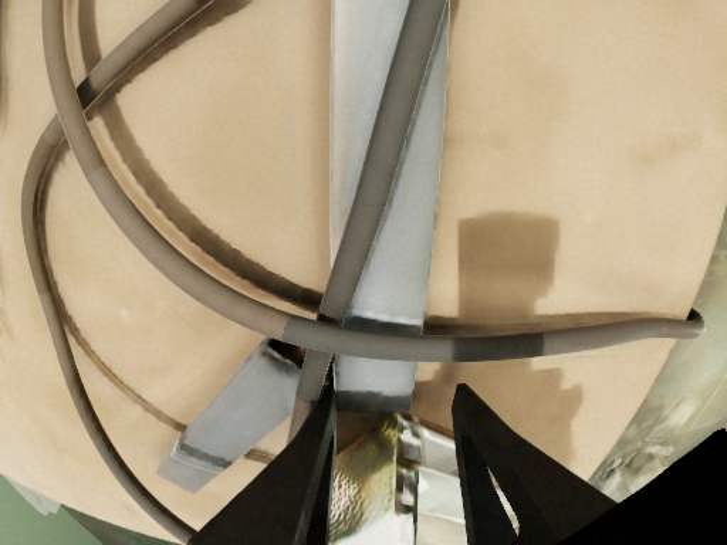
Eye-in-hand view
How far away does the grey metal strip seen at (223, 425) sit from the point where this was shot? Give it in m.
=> 0.125 m.
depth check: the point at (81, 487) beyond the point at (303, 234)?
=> Yes.
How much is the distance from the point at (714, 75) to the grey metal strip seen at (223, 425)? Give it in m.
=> 0.221 m.
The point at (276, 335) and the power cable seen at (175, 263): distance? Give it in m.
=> 0.030 m.
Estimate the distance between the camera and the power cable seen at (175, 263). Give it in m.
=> 0.079 m.
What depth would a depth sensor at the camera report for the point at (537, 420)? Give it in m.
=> 0.140 m.
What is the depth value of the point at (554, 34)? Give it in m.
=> 0.074 m.
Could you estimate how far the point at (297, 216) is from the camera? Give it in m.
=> 0.099 m.
